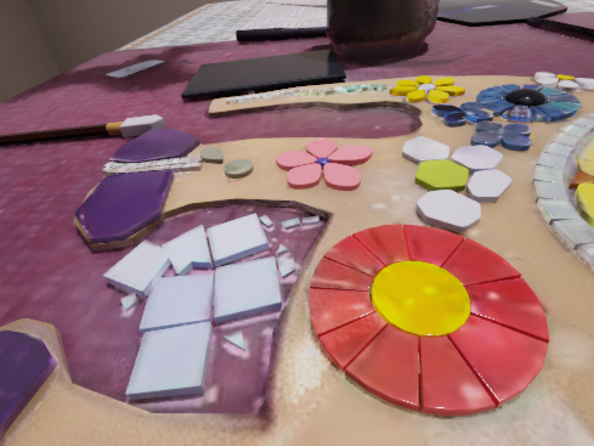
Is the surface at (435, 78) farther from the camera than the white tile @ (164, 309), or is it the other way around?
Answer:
That would be the surface at (435, 78).
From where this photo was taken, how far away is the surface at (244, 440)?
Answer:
Estimated at 0.075 m.
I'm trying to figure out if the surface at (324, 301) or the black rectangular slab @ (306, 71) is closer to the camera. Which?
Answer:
The surface at (324, 301), by the look of it.
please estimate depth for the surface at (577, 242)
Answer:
I'd say 0.107 m.
